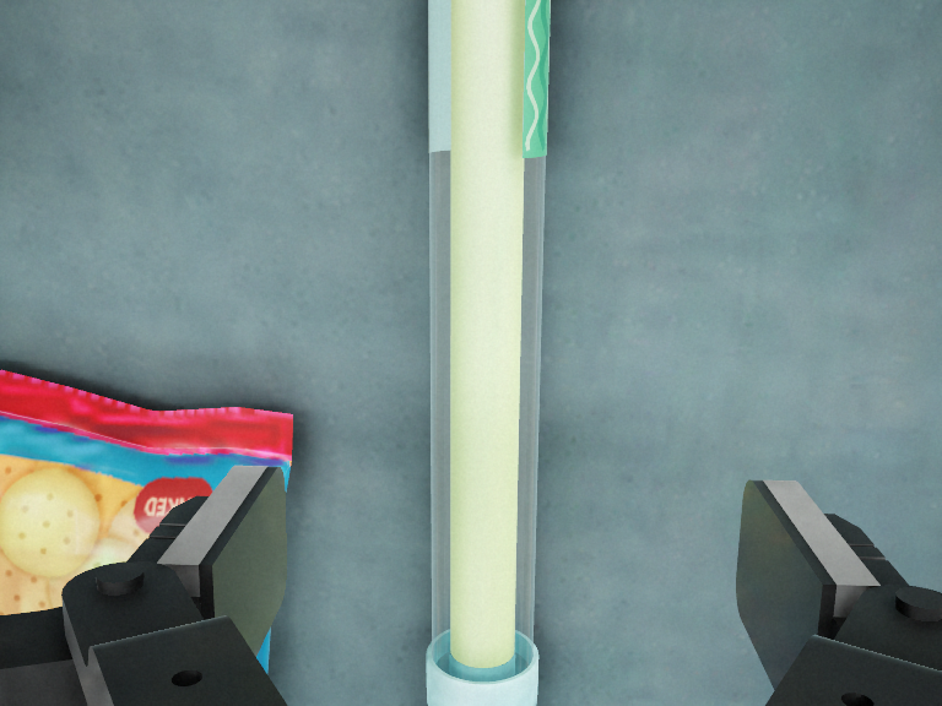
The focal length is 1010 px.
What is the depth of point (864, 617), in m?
0.105
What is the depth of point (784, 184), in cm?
26.5
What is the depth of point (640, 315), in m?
0.275
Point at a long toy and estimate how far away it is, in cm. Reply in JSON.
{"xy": [485, 161], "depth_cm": 23.1}
